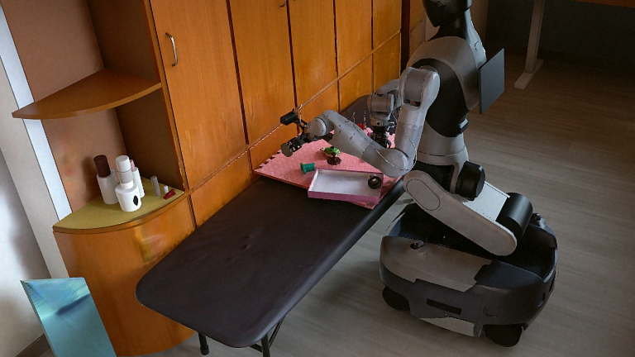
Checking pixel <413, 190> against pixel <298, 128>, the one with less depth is pixel <413, 190>.
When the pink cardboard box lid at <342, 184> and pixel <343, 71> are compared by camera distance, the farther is pixel <343, 71>.
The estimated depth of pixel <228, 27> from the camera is 8.0 feet.
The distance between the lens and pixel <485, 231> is 8.1 feet.
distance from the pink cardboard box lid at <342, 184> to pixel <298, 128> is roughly 1.7 feet
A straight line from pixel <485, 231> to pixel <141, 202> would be 4.4 feet long.
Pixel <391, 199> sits 8.8 feet from the camera.
